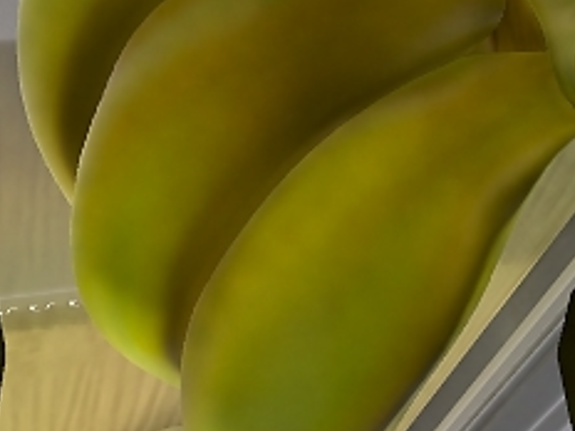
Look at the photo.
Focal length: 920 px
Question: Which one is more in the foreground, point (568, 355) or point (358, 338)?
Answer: Going with point (358, 338).

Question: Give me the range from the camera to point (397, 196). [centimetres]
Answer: 9.9 centimeters.

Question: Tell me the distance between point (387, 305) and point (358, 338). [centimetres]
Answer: My estimate is 0.6 centimeters.

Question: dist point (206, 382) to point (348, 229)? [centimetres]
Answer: Looks like 3.5 centimeters.

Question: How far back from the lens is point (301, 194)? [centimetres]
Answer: About 10.4 centimeters from the camera.

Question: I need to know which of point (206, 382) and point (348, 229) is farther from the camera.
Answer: That would be point (206, 382).

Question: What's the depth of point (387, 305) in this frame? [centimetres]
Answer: It's roughly 10.2 centimeters from the lens.

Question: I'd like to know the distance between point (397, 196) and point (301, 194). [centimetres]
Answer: Around 1.2 centimeters.

